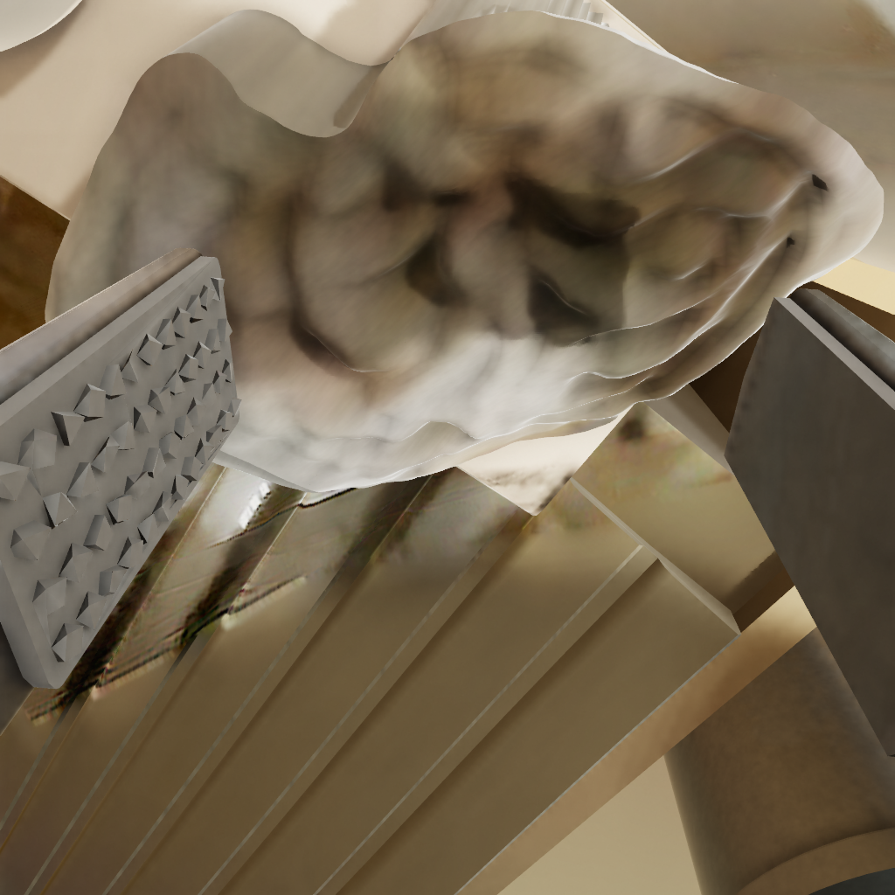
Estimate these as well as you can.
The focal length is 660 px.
- the point at column 436, row 82 distance (gripper tips) (centimeters): 4.9
- measured fingertip distance to the point at column 589, row 535 (centimeters): 12.3
- L/R of the point at column 723, row 22 w.r.t. gripper: right
